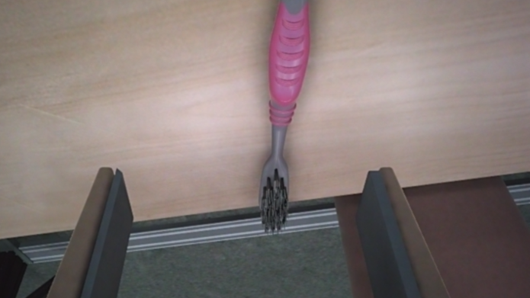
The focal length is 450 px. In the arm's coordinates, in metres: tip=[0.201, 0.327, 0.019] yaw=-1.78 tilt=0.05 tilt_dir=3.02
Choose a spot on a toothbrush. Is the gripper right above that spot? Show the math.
Toothbrush: pixel (287, 61)
Spot straight below the gripper: (243, 89)
Gap right in the image ~ 0.013 m
Gap up in the image ~ 0.021 m
Image right, in the arm's axes = (cos(yaw), sin(yaw)) = (cos(-1.78), sin(-1.78)) = (-0.208, -0.978)
Image up, in the arm's axes = (-sin(yaw), cos(yaw)) = (0.978, -0.208)
Move = gap right * image right + gap up * image up = 0.013 * (-0.208, -0.978) + 0.021 * (0.978, -0.208) = (0.018, -0.017) m
New position = tip + move = (0.201, 0.327) + (0.018, -0.017) = (0.219, 0.310) m
Distance to move = sqrt(0.018**2 + (-0.017)**2) = 0.025 m
Lined up (within 0.02 m)? 0.025 >= 0.02, so no
